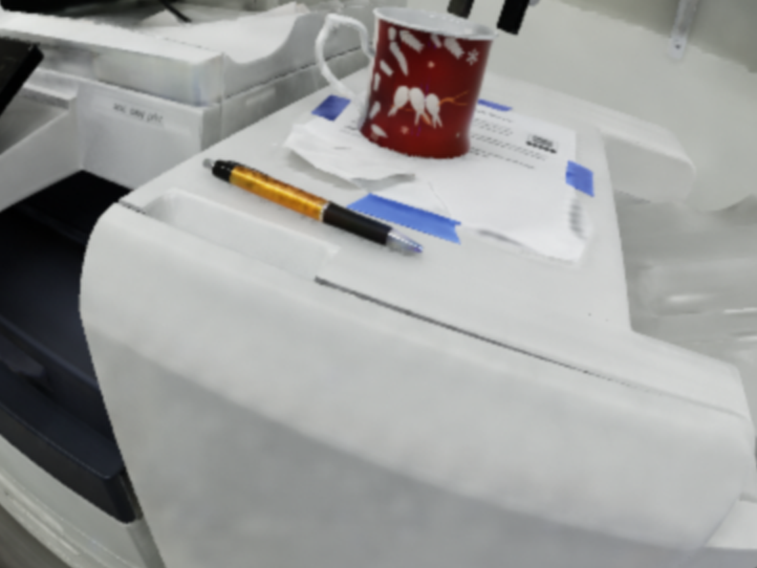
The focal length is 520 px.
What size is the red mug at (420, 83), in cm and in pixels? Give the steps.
True span ≈ 12.0 cm
Endpoints: (315, 58), (479, 97)
Span in the image = √((479 − 315)² + (97 − 58)²) = 169 px
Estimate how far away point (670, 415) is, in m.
0.18
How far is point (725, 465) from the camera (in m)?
0.17
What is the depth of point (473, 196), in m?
0.33
